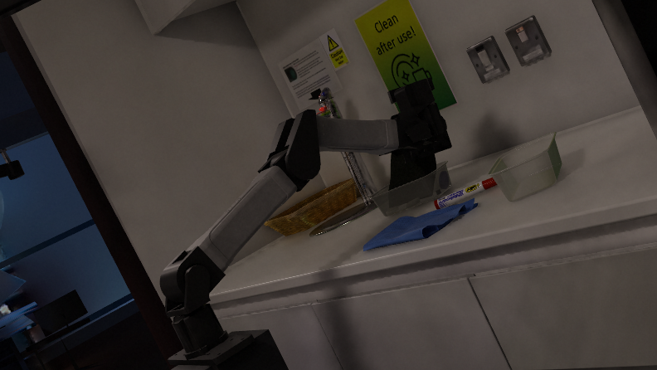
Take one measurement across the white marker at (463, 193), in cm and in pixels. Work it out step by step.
Physical size ≈ 9.8 cm
Edges: (434, 206), (482, 186)
Size in the image = √((482 − 434)² + (206 − 186)²) = 52 px
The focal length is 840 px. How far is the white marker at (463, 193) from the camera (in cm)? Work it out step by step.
Distance = focal length × physical size / size in the image = 840 × 9.8 / 52 = 158.3 cm
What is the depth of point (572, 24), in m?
1.655
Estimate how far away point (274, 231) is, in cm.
229.8
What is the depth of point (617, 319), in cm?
108.3
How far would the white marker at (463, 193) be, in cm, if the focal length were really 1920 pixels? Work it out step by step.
Distance = focal length × physical size / size in the image = 1920 × 9.8 / 52 = 361.8 cm
